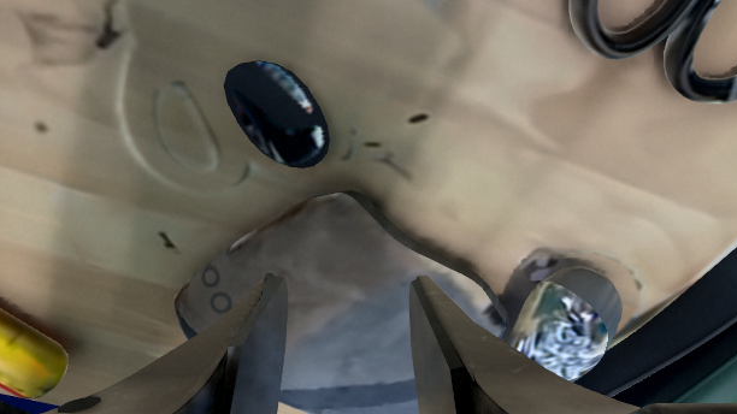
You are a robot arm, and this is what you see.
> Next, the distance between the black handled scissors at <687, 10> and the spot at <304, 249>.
About 14.0 cm apart.
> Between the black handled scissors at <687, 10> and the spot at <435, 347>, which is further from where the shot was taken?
That's the black handled scissors at <687, 10>.
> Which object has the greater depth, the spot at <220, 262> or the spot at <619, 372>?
I think the spot at <619, 372>.
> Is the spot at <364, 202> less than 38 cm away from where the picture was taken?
Yes
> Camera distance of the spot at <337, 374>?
I'd estimate 22.0 cm.
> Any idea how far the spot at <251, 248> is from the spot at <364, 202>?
My estimate is 4.7 cm.
